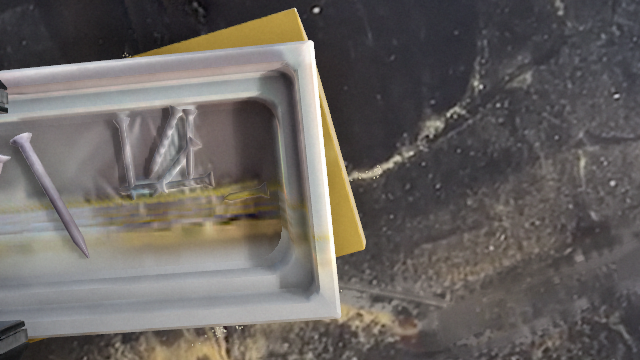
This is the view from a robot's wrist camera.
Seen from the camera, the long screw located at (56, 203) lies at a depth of 0.200 m.
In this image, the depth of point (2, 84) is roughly 0.152 m.
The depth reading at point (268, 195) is 0.196 m.
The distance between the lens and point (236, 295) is 0.193 m.
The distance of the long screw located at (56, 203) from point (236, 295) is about 0.062 m.
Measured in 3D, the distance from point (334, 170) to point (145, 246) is 0.064 m.
